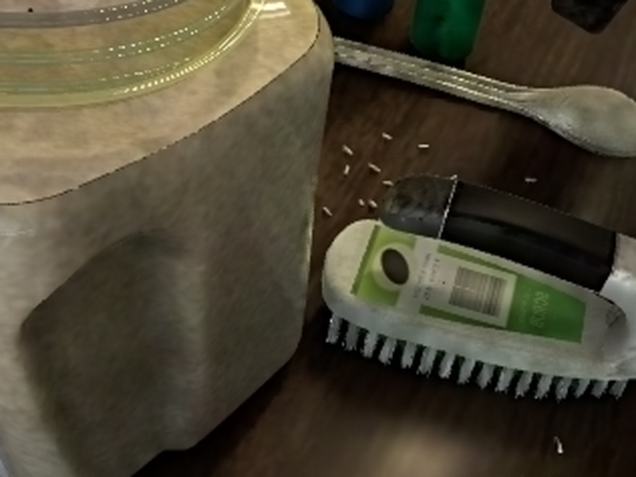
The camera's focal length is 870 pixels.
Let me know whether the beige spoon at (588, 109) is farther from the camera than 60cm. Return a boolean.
false
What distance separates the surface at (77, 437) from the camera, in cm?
20.8cm
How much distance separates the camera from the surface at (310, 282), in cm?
29.7cm
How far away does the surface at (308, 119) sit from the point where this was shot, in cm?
19.2cm
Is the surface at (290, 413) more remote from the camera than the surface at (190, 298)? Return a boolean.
true
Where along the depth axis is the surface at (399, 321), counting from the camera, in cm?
25.5cm
